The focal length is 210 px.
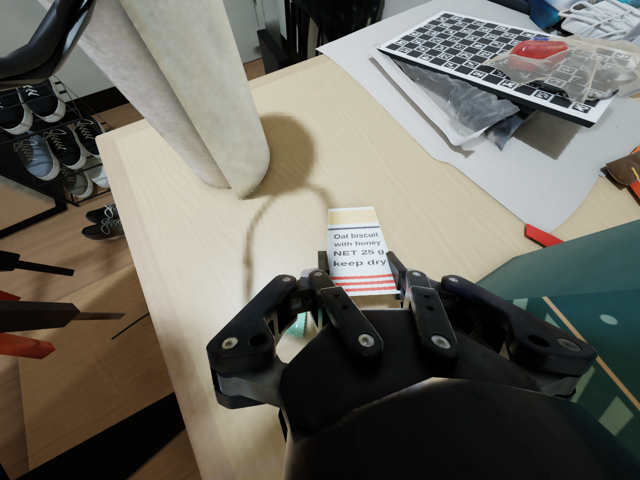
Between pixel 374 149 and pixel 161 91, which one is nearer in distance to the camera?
pixel 161 91

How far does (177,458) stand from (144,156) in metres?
1.073

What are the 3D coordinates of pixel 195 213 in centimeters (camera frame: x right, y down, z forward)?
(-14.9, -3.1, 24.6)

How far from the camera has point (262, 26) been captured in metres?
1.384

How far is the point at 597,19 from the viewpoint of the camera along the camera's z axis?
32.7 cm

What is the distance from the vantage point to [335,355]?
2.86 inches

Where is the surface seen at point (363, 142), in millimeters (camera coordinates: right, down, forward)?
(61, -137, 288)

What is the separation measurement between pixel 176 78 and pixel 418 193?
10.09 inches

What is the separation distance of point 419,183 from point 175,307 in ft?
1.040

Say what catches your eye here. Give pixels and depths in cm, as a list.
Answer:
- white packet (353, 234): 17.6 cm
- clear plastic bag (605, 59): 23.9 cm
- brown wrapper (625, 175): 26.2 cm
- clear plastic package (470, 113): 26.5 cm

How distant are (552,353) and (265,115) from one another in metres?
0.358

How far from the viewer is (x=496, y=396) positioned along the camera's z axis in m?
0.034

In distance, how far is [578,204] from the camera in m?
0.258

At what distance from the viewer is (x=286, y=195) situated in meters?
0.257

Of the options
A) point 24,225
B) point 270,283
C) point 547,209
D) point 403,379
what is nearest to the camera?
point 403,379

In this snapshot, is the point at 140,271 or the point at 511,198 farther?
the point at 511,198

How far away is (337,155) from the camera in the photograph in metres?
0.279

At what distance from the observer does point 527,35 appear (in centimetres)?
32.3
